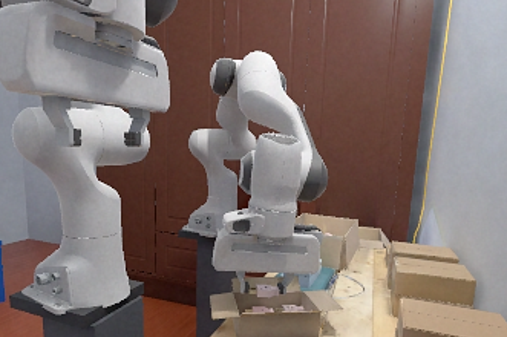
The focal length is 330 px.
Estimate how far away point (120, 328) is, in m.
0.70
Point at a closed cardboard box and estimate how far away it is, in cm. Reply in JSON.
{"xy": [420, 282], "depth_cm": 67.8}
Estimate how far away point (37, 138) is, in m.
0.55
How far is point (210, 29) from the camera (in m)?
1.61
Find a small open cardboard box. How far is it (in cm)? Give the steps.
Location: (300, 320)
Opposite edges: (211, 312), (340, 306)
Size in pixels = sqrt((340 - 211)^2 + (312 - 306)^2) = 129 px
Physical size ≈ 24.4 cm
Depth = focal length * physical size / size in pixels = 330 * 24.4 / 129 = 62.4 cm
